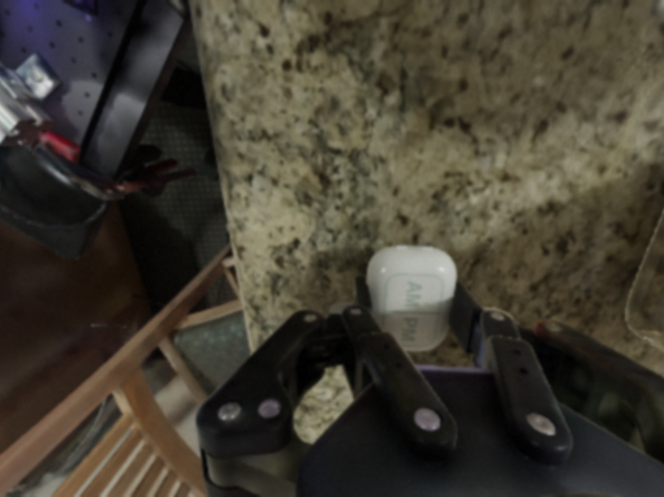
The camera's distance to the wooden chair at [220, 337] comes out to 0.65m.
The surface at [313, 61] has a depth from the camera of 0.15m.
The surface at [622, 69] lies at roughly 0.14m from the camera.
